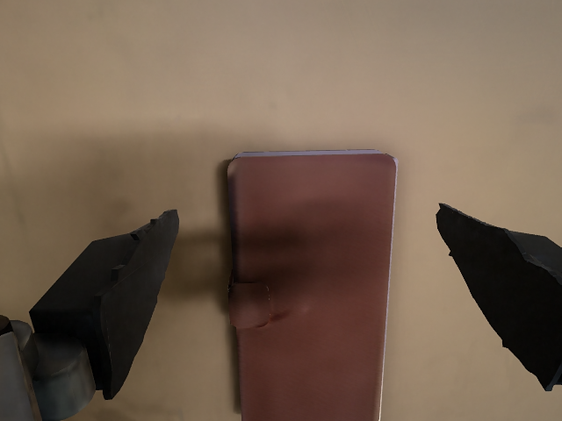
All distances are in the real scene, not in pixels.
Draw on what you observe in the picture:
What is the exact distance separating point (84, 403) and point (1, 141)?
0.601ft

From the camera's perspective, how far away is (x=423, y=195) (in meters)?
0.214

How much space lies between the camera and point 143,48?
18.8cm

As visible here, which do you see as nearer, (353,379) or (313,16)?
(313,16)

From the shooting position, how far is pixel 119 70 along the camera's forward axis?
191 mm

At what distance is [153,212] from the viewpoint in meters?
0.212

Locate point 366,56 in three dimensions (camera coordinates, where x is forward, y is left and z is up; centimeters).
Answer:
(19.3, -4.3, 7.7)

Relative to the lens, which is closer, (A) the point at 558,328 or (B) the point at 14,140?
(A) the point at 558,328

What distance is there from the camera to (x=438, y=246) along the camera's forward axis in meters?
0.222

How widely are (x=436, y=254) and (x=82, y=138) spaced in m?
0.204

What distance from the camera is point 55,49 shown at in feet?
0.612

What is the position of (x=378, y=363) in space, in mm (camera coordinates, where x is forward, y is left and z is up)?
(221, -56, -88)

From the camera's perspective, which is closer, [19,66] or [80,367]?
[80,367]

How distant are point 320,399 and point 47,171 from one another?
19.8cm

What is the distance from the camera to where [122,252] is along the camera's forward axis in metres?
0.086

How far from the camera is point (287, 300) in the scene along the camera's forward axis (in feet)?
0.683

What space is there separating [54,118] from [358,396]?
22.5 centimetres
